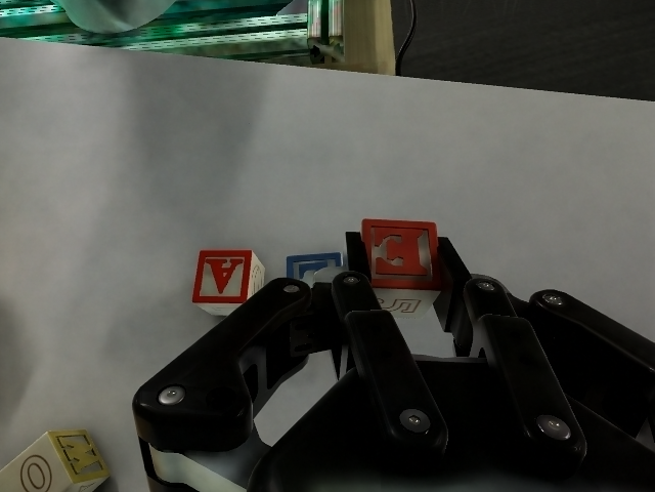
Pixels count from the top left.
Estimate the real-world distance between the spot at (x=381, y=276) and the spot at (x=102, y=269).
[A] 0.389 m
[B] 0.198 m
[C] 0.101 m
[B]
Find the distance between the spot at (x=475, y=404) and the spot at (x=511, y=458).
0.013 m
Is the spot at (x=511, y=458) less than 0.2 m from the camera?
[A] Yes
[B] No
[A]
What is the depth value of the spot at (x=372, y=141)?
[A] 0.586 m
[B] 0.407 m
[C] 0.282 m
[C]
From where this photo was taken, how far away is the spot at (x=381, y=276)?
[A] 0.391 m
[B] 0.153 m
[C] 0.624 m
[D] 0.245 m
[B]
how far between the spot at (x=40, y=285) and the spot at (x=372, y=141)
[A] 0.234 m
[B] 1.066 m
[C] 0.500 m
[A]
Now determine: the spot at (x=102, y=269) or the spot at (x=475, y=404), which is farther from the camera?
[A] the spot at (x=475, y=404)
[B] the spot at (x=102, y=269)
[B]
